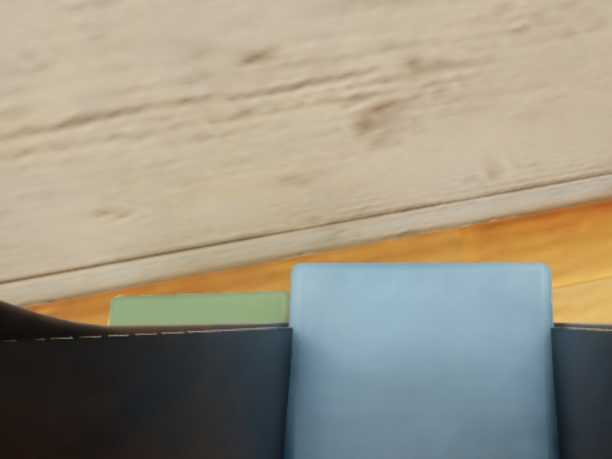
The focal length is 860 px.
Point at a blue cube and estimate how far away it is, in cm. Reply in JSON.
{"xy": [455, 370], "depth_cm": 9.1}
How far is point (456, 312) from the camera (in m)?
0.092
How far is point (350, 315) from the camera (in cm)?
9.2
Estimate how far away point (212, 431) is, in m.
0.063
